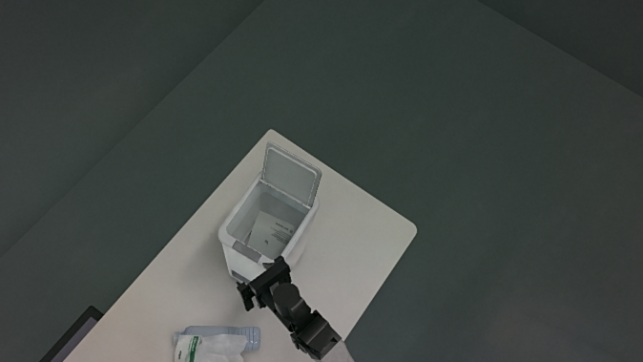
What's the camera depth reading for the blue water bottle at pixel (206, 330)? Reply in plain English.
Roughly 182 cm from the viewpoint.
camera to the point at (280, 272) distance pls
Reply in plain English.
Looks like 139 cm.
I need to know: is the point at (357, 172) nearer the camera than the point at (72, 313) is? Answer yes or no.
No
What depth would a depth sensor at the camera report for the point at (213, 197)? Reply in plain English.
The point at (213, 197) sits about 206 cm away.
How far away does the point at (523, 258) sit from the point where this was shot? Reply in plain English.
Around 290 cm.
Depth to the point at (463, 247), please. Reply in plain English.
Estimated at 289 cm.
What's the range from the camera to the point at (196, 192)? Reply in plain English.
Looks like 287 cm.
